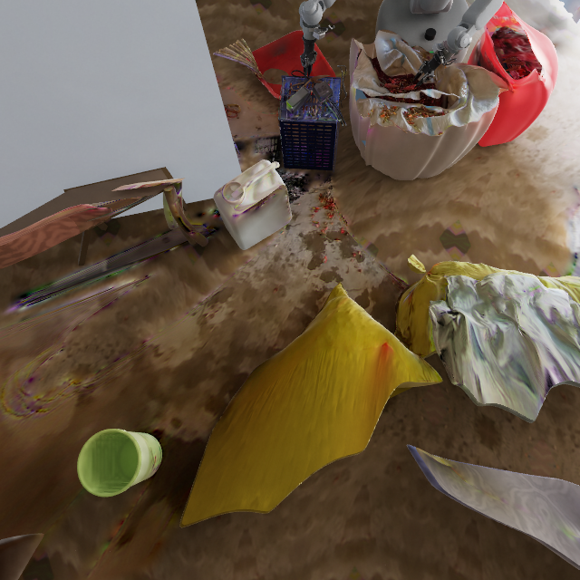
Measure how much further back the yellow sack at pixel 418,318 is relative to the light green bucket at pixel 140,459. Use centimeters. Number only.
30
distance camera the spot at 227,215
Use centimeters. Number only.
214
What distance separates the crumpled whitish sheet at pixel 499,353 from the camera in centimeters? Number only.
196
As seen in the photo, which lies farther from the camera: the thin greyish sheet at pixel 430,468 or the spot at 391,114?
spot at 391,114
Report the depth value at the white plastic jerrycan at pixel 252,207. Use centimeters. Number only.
214
